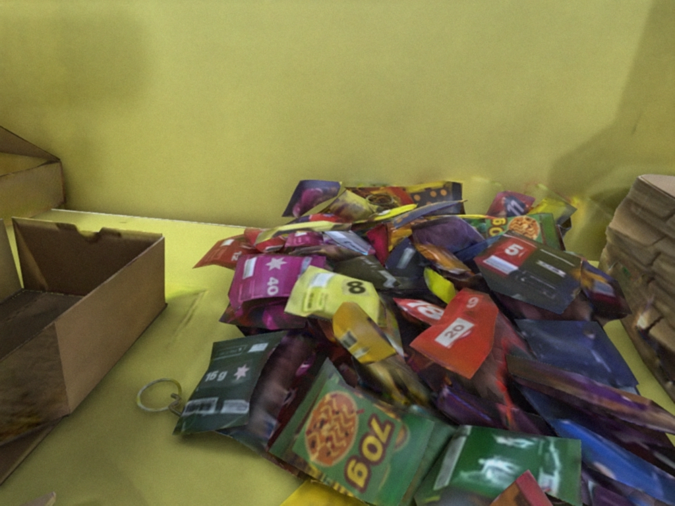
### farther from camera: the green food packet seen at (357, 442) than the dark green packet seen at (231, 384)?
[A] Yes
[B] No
[B]

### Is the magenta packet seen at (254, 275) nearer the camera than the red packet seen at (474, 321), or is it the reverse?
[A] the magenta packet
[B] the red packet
[B]

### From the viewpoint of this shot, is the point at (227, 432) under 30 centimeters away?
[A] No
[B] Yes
[B]

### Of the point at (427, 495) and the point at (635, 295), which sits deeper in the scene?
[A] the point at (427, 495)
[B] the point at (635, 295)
[B]

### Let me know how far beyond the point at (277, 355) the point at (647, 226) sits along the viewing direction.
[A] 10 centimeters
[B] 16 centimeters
[A]

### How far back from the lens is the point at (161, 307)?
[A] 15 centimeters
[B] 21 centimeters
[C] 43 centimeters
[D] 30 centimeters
[D]

